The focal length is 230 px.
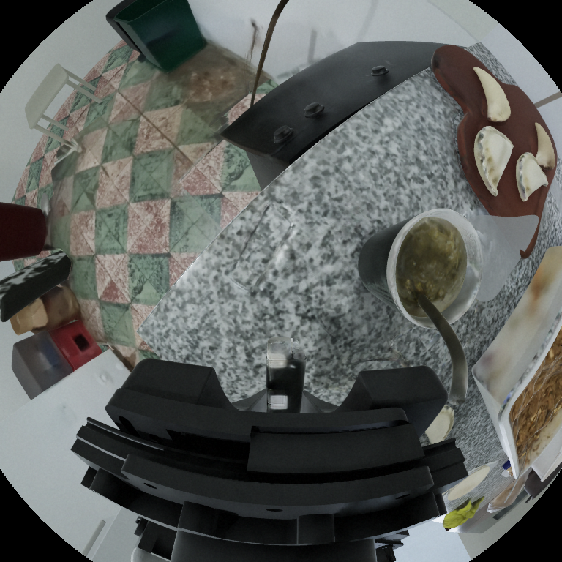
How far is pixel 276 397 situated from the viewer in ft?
0.46

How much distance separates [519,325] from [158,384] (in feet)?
1.15

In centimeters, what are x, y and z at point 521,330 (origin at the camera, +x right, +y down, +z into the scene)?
(29.0, 6.0, 16.9)

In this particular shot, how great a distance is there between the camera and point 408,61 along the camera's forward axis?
220mm

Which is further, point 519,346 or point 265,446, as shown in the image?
point 519,346

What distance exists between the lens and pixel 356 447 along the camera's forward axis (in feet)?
0.10

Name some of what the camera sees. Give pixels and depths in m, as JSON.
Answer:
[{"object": "black lighter", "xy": [285, 364], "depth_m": 0.135}, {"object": "uncooked empanada", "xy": [489, 151], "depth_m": 0.143}, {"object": "white tray", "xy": [536, 312], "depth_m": 0.159}, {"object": "metal drinking straw", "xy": [457, 362], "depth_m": 0.080}, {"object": "black mate cup", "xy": [411, 254], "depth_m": 0.131}]

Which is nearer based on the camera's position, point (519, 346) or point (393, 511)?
point (393, 511)

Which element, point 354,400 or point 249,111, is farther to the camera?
point 249,111

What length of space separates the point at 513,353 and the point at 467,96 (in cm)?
30.8

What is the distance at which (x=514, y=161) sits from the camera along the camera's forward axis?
16.0 cm

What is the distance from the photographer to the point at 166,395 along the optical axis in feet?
0.12

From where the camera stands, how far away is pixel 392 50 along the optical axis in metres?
0.27

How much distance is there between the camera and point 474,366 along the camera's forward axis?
209 mm

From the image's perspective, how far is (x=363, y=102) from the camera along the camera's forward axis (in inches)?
8.28

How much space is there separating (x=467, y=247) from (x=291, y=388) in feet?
0.51

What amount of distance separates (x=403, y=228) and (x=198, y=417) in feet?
0.43

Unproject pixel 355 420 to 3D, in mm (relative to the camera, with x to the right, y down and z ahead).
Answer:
(13, 24, 33)
